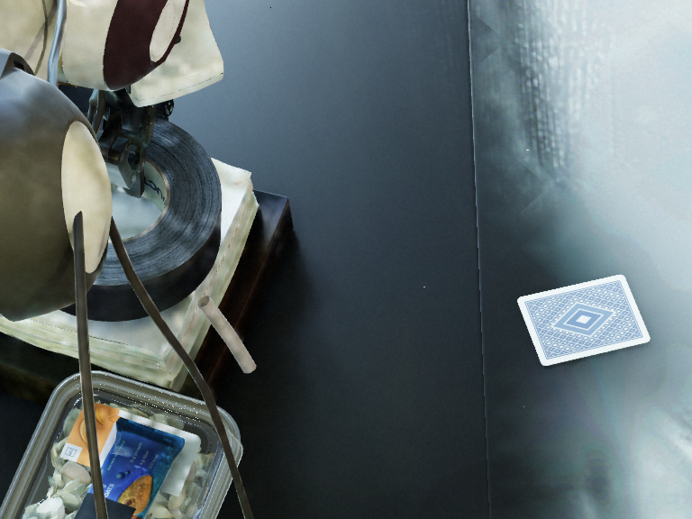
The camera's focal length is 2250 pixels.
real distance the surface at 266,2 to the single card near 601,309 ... 40 cm.
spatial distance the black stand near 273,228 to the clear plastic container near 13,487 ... 30 cm.
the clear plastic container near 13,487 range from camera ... 155 cm.
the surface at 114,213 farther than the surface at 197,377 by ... 59 cm.
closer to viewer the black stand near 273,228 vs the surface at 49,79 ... The surface at 49,79.
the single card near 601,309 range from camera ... 174 cm.
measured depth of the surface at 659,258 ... 177 cm.
